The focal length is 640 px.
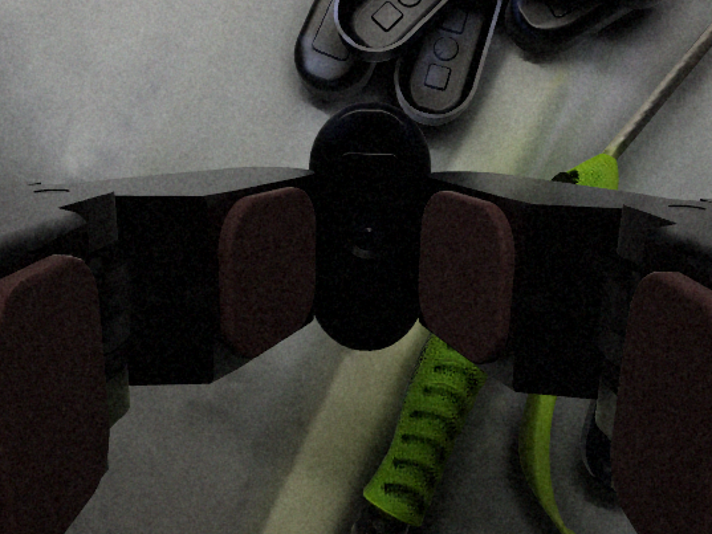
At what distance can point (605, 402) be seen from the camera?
10.1 centimetres

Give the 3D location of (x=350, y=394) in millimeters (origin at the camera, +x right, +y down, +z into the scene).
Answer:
(-2, 44, 222)

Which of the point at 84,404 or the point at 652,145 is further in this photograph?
the point at 652,145

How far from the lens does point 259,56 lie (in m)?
0.234

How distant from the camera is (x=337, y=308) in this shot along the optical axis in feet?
0.479

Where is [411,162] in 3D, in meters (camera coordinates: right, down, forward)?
(0.012, -0.023, 0.139)

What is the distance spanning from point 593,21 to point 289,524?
0.198 metres

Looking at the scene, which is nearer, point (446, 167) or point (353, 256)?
point (353, 256)

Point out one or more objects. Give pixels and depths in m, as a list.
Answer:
- black shell (545, 16): 0.214 m
- green air blow gun (428, 398): 0.199 m

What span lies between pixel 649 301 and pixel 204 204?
2.64 inches

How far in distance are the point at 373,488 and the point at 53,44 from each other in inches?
7.71

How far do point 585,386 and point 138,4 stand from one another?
21.1 cm

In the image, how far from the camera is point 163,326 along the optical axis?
10.9cm

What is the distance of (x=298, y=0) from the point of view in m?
0.234

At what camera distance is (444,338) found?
128mm

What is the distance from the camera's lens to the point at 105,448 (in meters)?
0.080

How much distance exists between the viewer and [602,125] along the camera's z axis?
0.733ft

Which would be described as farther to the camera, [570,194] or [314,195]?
[314,195]
